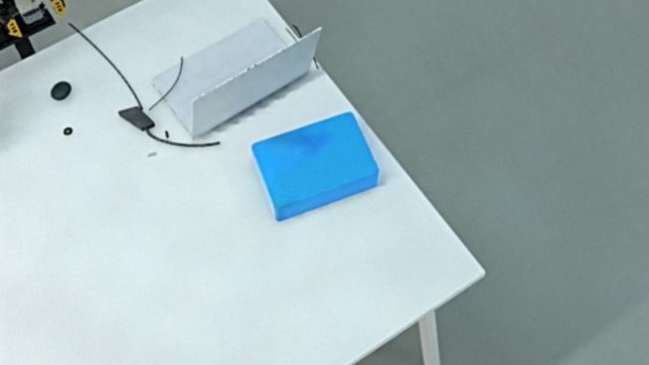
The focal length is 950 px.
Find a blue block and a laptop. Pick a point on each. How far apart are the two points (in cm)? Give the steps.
Blue block: pixel (308, 171), depth ≈ 236.4 cm
Laptop: pixel (236, 81), depth ≈ 231.6 cm
Gap in the image plane ≈ 28.4 cm
Depth gap = 236.4 − 231.6 = 4.8 cm
Distance = √(gap in the image plane² + depth gap²) = √(28.4² + 4.8²) = 28.8 cm
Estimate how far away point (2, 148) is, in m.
2.474
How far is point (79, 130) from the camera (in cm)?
250.8
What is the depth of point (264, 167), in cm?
236.8
